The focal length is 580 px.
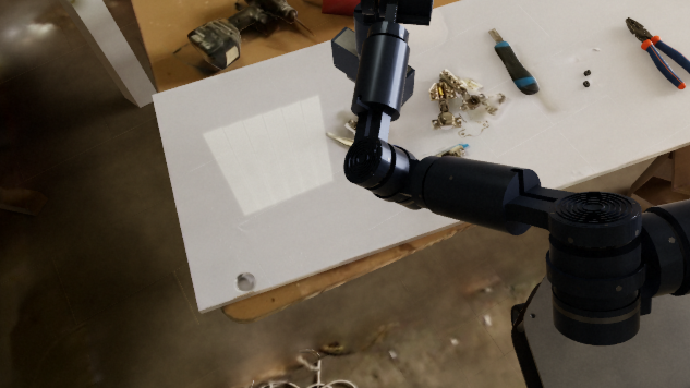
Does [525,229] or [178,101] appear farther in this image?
[178,101]

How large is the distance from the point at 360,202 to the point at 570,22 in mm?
641

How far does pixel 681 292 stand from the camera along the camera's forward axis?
633 millimetres

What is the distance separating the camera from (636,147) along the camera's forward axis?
1144 mm

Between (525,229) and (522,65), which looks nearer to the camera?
(525,229)

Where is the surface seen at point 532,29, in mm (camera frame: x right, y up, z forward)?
(417, 365, 1286)

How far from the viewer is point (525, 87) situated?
3.961 feet

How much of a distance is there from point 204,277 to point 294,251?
0.574 feet

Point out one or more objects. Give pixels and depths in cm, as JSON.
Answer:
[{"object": "cordless drill", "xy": [210, 45], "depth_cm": 124.9}]

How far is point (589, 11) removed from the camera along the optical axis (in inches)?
51.18

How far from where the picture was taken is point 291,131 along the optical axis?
1207 mm

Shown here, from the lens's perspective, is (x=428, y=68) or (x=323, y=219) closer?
(x=323, y=219)

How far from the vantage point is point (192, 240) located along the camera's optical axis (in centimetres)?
111.2

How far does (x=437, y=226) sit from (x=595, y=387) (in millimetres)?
615

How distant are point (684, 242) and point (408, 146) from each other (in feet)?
2.041

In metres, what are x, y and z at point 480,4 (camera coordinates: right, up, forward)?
(0.310, 0.434, 1.326)

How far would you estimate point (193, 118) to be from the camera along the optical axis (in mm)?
1235

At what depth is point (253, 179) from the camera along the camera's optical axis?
3.813 feet
